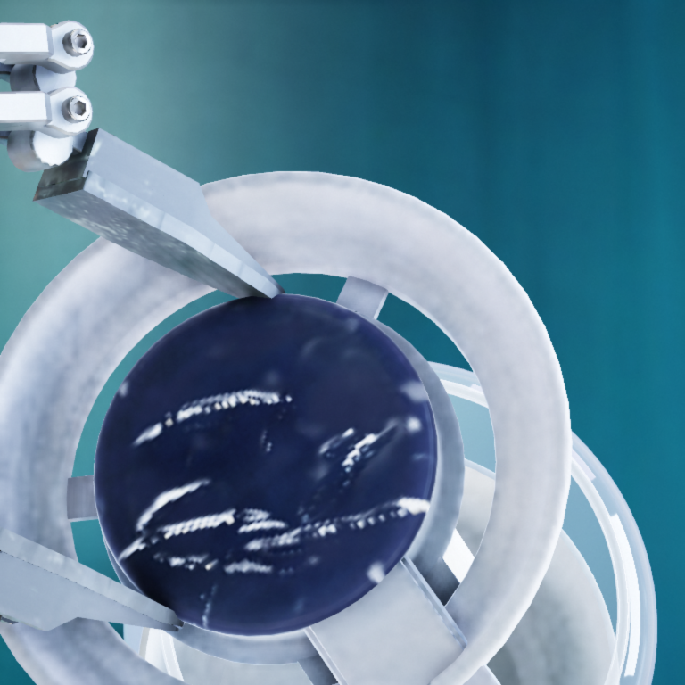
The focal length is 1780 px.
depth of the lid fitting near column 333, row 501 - 368 millimetres
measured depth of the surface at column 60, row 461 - 399 millimetres
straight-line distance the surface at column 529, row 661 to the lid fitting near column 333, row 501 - 342 millimetres
